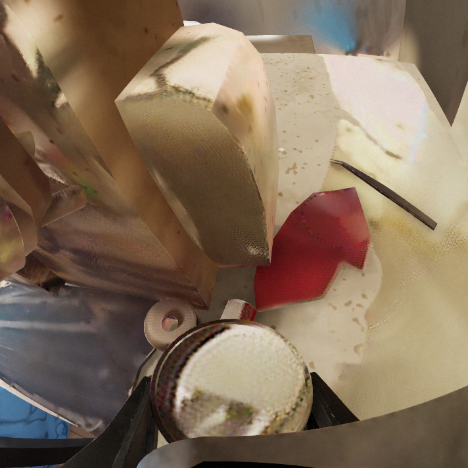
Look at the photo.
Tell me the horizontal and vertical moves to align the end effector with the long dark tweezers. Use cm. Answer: 15.6 cm right and 2.4 cm up, then it's aligned.
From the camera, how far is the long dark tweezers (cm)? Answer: 23.7 cm, roughly.
